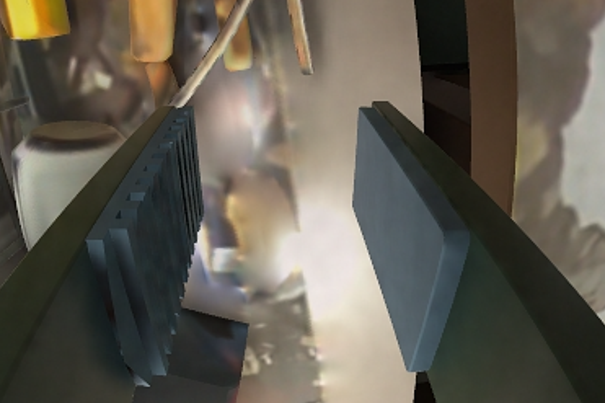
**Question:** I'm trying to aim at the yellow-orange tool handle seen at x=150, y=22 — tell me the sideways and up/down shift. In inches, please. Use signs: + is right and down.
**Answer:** -1.5, -1.0

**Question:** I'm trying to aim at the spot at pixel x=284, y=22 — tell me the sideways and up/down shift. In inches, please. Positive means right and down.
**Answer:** 0.2, -0.9

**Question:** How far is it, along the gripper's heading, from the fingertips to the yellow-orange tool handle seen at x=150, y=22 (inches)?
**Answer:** 2.1

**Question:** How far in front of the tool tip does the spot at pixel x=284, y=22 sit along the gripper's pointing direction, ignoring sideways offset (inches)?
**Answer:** 2.7

